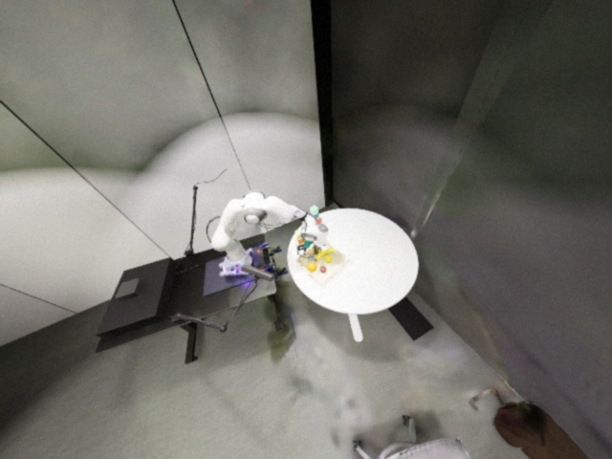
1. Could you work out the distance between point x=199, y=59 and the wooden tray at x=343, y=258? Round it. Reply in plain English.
The straight-line distance between point x=199, y=59 and the wooden tray at x=343, y=258 is 1.9m.
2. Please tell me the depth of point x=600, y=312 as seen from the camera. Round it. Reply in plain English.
Measured from the camera, point x=600, y=312 is 0.8m away.
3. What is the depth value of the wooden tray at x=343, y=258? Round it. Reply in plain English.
The distance from the camera to the wooden tray at x=343, y=258 is 1.5m.
